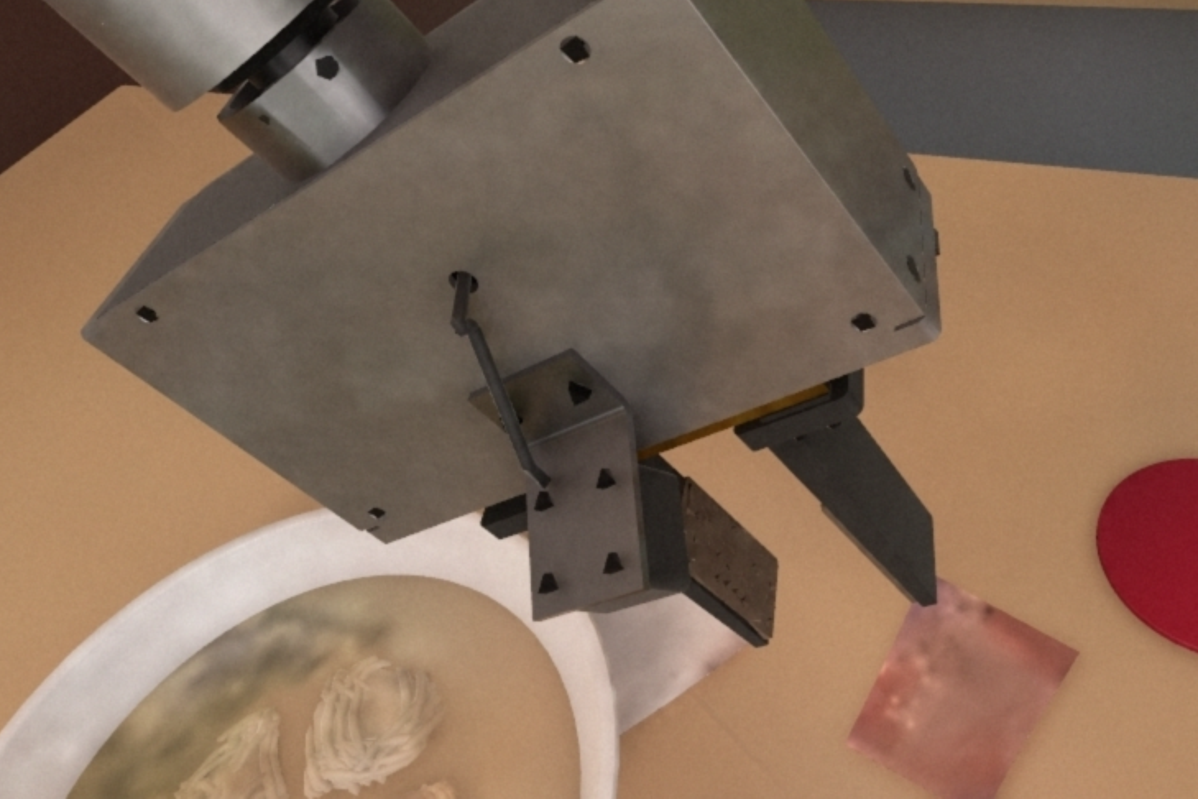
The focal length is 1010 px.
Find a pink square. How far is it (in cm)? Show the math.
Location: (965, 719)
Edge pixels: (912, 781), (1004, 611)
Apparent size = √((1004 - 912)² + (781 - 611)²) = 193 px
Actual size ≈ 7.7 cm
Depth = focal length · actual size / apparent size = 1010 · 7.7 / 193 = 40.3 cm
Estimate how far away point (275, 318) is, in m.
0.193
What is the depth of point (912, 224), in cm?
18.9
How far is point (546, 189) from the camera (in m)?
0.165
